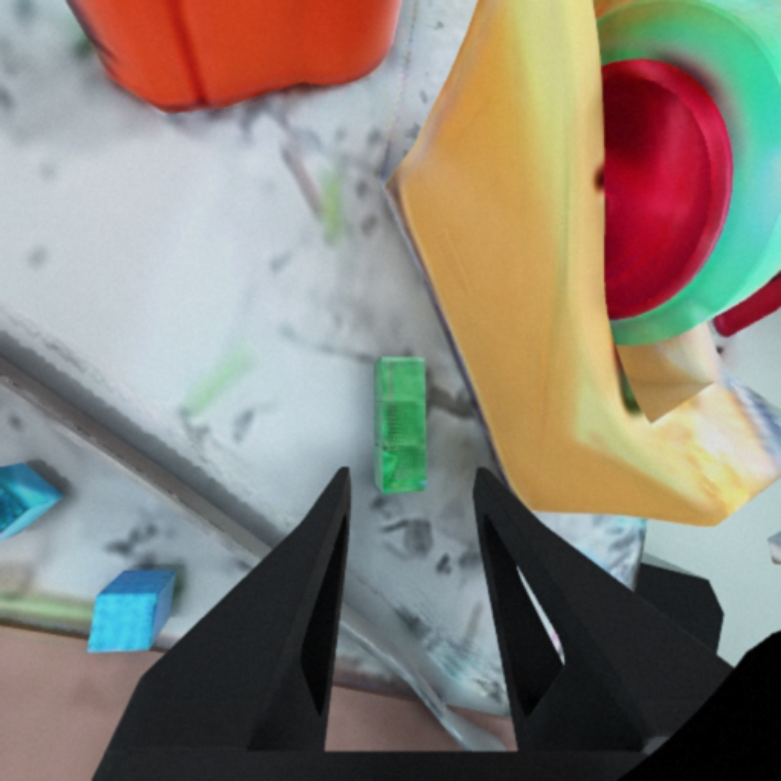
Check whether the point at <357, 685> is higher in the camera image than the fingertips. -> No
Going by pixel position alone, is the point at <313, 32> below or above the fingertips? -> Above
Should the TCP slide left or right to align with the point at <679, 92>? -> Right
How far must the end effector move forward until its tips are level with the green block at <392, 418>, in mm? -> 36mm
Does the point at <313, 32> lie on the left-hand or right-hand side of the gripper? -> Left
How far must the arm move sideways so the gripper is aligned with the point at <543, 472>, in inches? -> Right by 2.4in
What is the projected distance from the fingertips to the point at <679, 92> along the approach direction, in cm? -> 2.2cm
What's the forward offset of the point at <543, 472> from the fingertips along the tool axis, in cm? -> 2.5cm
